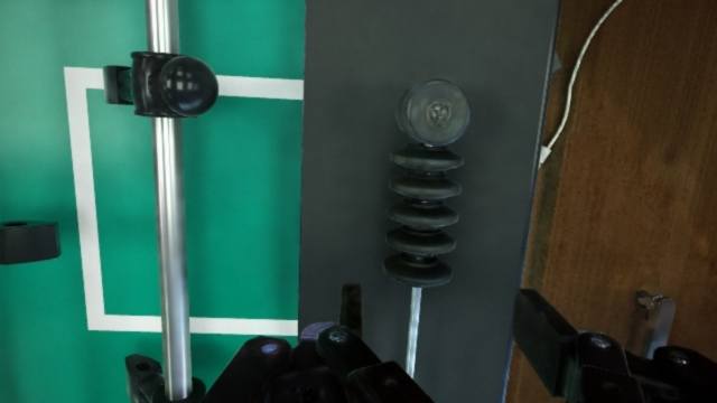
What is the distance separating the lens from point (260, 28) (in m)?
0.29

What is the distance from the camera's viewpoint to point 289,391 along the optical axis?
0.11 meters

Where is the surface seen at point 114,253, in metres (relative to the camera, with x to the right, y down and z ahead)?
(-0.190, 0.041, 0.326)

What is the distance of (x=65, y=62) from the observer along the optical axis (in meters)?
0.29

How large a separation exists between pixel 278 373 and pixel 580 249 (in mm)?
1216

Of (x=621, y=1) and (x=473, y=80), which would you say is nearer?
(x=473, y=80)

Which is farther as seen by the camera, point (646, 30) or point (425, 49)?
point (646, 30)

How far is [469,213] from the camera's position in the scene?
8.21 inches

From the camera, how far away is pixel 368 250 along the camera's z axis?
0.691 feet

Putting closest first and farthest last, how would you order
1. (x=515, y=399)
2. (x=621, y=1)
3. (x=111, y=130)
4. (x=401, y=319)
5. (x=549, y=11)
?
(x=549, y=11) < (x=401, y=319) < (x=111, y=130) < (x=621, y=1) < (x=515, y=399)

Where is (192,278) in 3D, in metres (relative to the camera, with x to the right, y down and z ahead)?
(-0.132, 0.061, 0.333)

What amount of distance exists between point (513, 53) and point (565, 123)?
3.258 feet

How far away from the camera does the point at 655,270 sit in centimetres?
116.8

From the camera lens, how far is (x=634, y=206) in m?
1.12

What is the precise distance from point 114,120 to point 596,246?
1.19 m

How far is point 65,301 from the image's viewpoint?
0.33 metres

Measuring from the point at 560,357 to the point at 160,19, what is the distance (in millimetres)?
232
